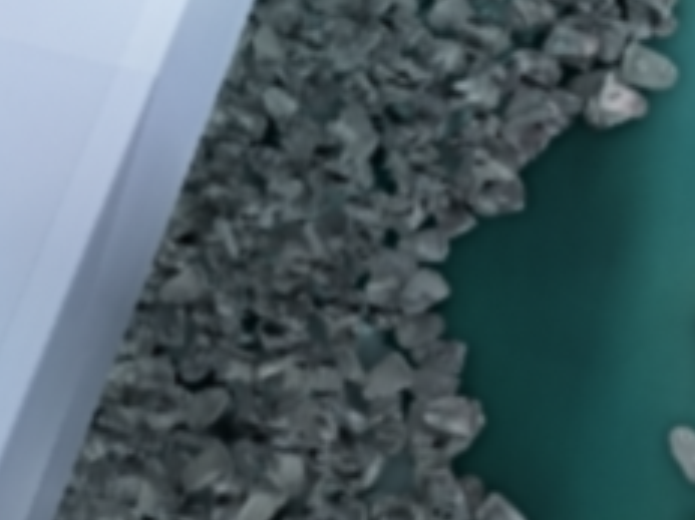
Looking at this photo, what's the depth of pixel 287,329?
0.525 meters.

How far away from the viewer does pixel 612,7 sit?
0.560 meters.

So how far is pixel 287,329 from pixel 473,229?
0.114 meters.

